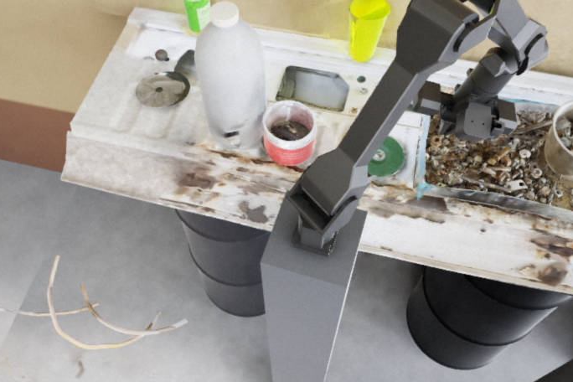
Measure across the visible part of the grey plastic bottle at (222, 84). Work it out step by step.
Actual span ~ 11.7 cm
Endpoints: (200, 87), (265, 79)
Span in pixels = sqrt((265 - 200)**2 + (87 - 79)**2) = 65 px
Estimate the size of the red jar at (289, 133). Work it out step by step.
Actual span ~ 12.4 cm
Endpoints: (289, 100), (289, 165)
Span in pixels = 165 - 100 = 65 px
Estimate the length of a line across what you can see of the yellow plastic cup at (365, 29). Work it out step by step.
Actual span ~ 6.6 cm
Endpoints: (349, 29), (381, 30)
Span in pixels = sqrt((381 - 349)**2 + (30 - 29)**2) = 32 px
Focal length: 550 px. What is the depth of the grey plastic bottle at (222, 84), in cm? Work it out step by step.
Distance from the camera = focal length * actual span / span in pixels = 550 * 11.7 / 65 = 99.0 cm
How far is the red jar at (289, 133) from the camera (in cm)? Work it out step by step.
Distance from the camera = focal length * actual span / span in pixels = 550 * 12.4 / 65 = 104.9 cm
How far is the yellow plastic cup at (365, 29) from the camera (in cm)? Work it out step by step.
Distance from the camera = focal length * actual span / span in pixels = 550 * 6.6 / 32 = 113.4 cm
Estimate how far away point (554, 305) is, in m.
1.33
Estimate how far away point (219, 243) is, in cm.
146.8
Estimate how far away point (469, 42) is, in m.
0.63
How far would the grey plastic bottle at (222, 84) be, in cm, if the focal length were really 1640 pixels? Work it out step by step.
Distance from the camera = focal length * actual span / span in pixels = 1640 * 11.7 / 65 = 295.2 cm
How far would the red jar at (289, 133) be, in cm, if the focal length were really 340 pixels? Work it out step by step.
Distance from the camera = focal length * actual span / span in pixels = 340 * 12.4 / 65 = 64.9 cm
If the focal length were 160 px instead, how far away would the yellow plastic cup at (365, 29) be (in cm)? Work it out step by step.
Distance from the camera = focal length * actual span / span in pixels = 160 * 6.6 / 32 = 33.0 cm
